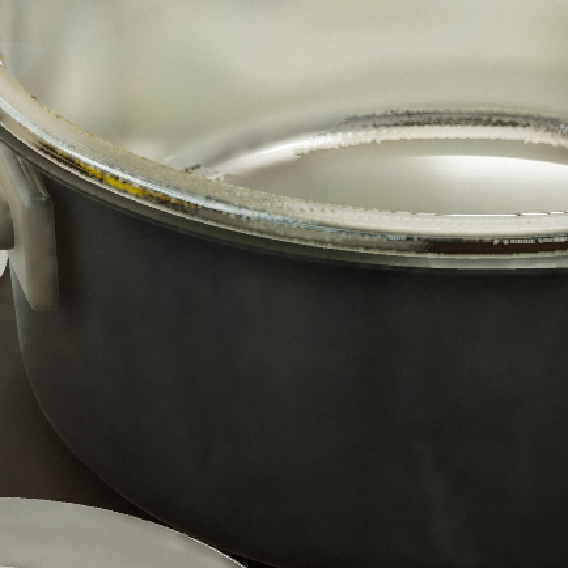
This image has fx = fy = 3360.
Input: Depth reading at the point at (168,474)? Reply in plain English.
Output: The point at (168,474) sits about 0.622 meters away.
Input: Depth reading at the point at (5,176)? Reply in plain English.
Output: The point at (5,176) sits about 0.620 meters away.
Input: Depth reading at the point at (118,436)? Reply in plain English.
Output: The point at (118,436) sits about 0.628 meters away.
Input: Depth reading at the point at (42,428)? Reply in plain English.
Output: The point at (42,428) sits about 0.672 meters away.
Input: Depth reading at the point at (334,245)? Reply in plain English.
Output: The point at (334,245) sits about 0.563 meters away.
